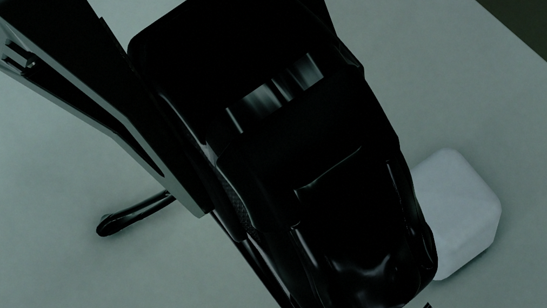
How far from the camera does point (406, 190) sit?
46.1cm

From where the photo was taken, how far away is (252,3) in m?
0.460

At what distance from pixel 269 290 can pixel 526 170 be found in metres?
0.216

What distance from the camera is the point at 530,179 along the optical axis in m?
0.698

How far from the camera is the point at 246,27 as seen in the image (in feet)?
1.495

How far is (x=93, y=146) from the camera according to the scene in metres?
0.706

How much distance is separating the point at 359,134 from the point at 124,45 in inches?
11.20

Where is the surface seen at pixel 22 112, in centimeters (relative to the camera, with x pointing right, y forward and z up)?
(-9.6, 71.2, 1.6)

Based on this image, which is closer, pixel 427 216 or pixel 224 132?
pixel 224 132

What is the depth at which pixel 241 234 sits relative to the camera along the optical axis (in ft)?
1.570

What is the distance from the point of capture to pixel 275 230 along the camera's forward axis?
1.490 ft

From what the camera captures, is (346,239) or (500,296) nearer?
(346,239)

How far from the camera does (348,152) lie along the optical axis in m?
0.448

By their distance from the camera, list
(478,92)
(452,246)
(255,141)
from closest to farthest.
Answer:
(255,141) < (452,246) < (478,92)

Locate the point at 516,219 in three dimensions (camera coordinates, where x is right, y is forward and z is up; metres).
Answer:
(0.091, 0.692, -0.024)

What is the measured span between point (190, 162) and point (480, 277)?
0.761 ft

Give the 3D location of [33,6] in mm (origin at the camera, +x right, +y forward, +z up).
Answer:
(-59, 454, 36)

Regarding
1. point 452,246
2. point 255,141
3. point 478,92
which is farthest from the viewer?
point 478,92

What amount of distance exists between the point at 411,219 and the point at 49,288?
245 mm

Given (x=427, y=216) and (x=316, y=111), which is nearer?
(x=316, y=111)

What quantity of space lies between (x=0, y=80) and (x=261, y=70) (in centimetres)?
28.6

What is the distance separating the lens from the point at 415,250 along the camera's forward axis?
0.483 m
